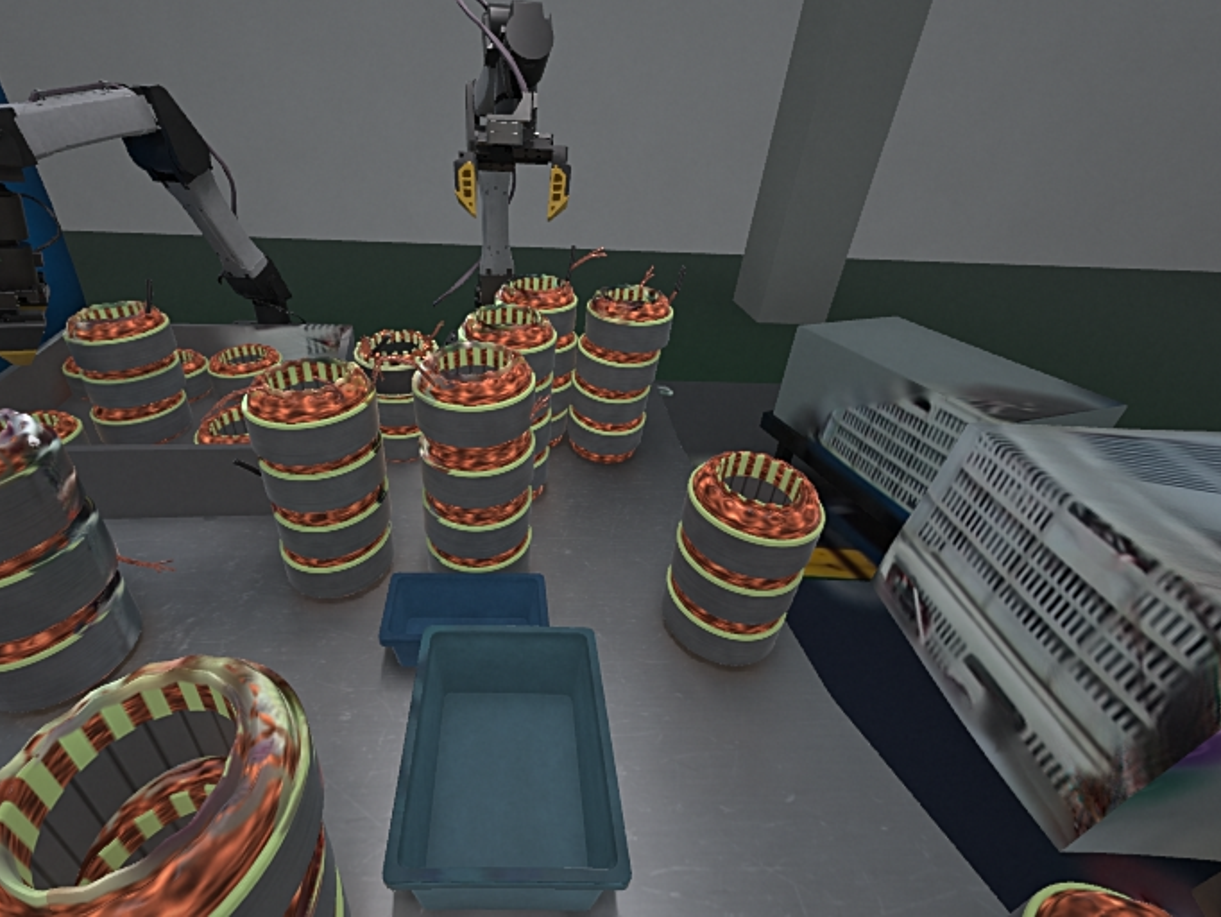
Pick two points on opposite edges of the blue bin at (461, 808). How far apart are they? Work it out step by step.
Physical span: about 14.0 cm
Edge pixels: (399, 766), (615, 769)
Span in pixels = sqrt((615 - 399)^2 + (769 - 766)^2) = 216 px
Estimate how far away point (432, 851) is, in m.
0.359
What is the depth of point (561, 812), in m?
0.382
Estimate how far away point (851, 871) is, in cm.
36.3
